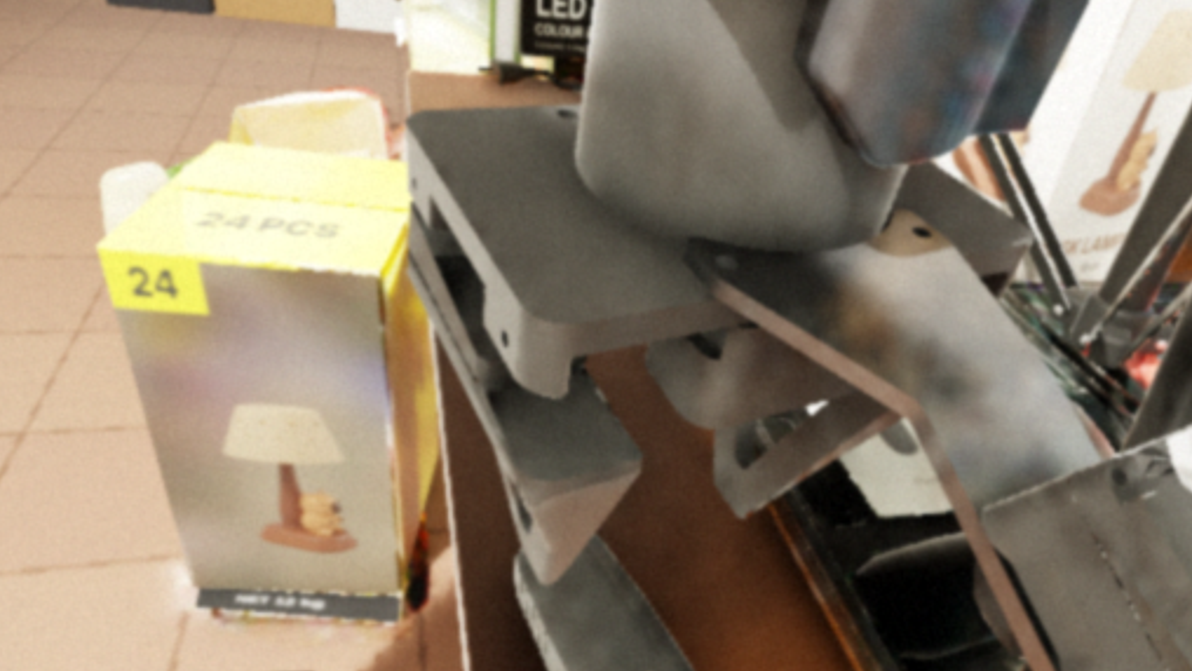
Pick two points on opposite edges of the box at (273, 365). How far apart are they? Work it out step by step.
Physical size ≈ 70.0 cm
Endpoints: (243, 145), (309, 616)
Apparent size = sqrt((309 - 243)^2 + (616 - 145)^2) = 476 px
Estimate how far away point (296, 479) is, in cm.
111.1
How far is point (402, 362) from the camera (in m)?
1.115
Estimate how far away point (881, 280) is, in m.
0.121
